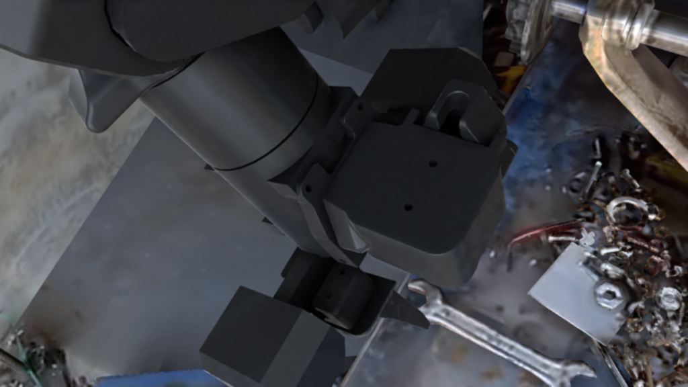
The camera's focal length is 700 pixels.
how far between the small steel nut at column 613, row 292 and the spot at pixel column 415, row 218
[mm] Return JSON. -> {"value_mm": 168}
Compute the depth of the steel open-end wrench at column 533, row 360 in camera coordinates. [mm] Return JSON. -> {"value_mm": 371}
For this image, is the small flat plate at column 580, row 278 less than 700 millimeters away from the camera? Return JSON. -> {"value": true}
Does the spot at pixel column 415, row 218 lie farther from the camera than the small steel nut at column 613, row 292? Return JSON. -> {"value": false}
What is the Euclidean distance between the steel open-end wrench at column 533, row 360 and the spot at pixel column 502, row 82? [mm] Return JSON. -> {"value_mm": 386}
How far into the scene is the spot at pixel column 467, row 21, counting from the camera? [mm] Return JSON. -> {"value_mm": 561}
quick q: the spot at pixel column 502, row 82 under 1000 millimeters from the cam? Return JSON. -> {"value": true}
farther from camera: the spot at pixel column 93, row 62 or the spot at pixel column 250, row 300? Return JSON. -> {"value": "spot at pixel column 250, row 300"}
